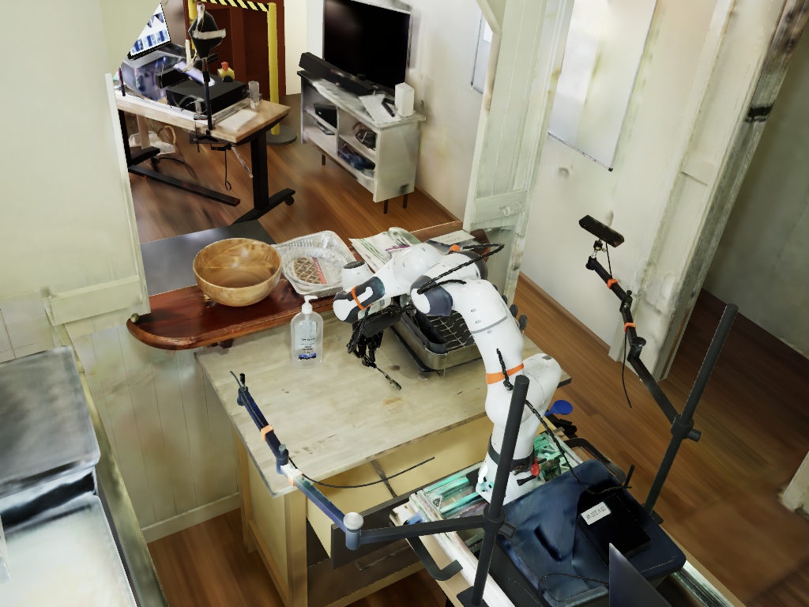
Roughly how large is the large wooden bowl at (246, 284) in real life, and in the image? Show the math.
Actual size ~ 26.6 cm
Opposite edges: (193, 272), (281, 272)
Size in the image = 281 - 193 = 88 px
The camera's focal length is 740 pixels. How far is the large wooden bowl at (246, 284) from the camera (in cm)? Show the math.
Depth = focal length * actual size / size in the image = 740 * 26.6 / 88 = 223.7 cm
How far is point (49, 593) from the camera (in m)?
1.588
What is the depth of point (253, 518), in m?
2.760
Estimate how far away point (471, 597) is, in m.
1.769
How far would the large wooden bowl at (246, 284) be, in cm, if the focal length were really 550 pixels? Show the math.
Depth = focal length * actual size / size in the image = 550 * 26.6 / 88 = 166.2 cm
